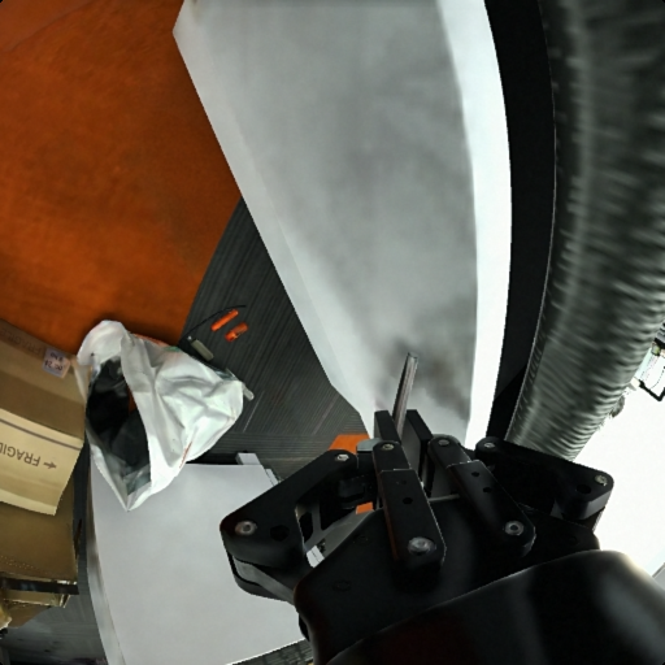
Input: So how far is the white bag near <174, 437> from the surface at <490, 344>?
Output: 47.6 cm
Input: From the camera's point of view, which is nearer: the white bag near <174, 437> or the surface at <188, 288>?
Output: The white bag near <174, 437>
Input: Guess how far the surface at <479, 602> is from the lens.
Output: 2.9 cm
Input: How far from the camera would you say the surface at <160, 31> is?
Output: 29.5 cm
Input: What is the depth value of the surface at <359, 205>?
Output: 10.4 cm
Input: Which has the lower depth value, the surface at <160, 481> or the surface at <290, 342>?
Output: The surface at <160, 481>
